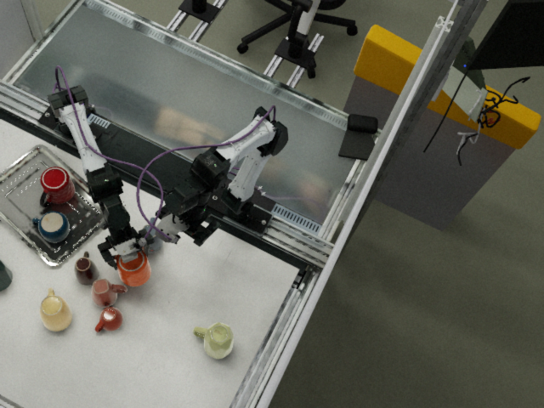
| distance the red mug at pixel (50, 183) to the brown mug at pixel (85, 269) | 0.3 meters |
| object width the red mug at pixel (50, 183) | 0.1 meters |
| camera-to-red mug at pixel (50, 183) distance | 1.9 meters |
